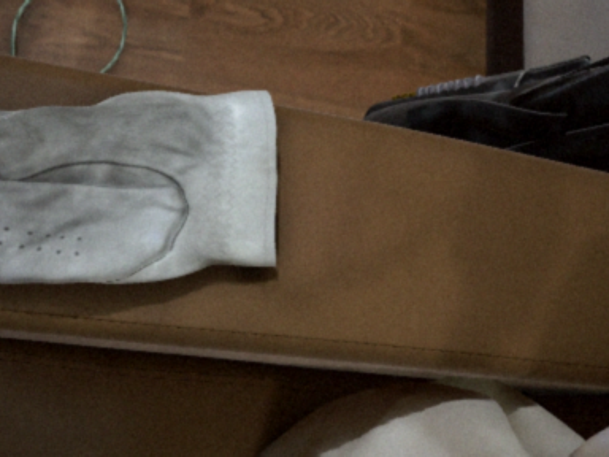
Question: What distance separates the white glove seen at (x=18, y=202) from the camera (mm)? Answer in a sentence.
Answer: It's about 214 millimetres away.

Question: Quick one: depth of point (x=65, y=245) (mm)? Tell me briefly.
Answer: 224 millimetres or so.

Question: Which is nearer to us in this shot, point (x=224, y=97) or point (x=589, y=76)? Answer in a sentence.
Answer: The closer one is point (x=224, y=97).

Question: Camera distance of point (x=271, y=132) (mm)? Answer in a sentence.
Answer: The depth is 258 millimetres.

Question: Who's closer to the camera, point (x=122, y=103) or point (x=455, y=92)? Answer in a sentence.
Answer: I'd say point (x=122, y=103).

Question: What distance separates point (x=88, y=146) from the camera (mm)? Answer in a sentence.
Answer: I'd say 224 millimetres.

